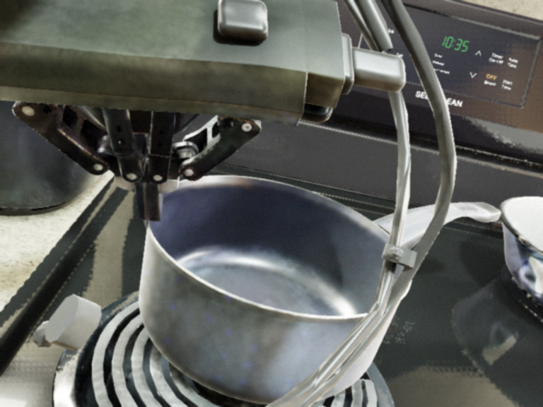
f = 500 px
Figure out whether the spot at pixel (288,130) or the spot at pixel (71,247) is nearer the camera. Answer: spot at pixel (71,247)
Farther one, the spot at pixel (512,59) or the spot at pixel (90,165)? Answer: spot at pixel (512,59)
distance camera the spot at pixel (231,22)
Report lengths in centimeters. Digits only. Answer: 14.0
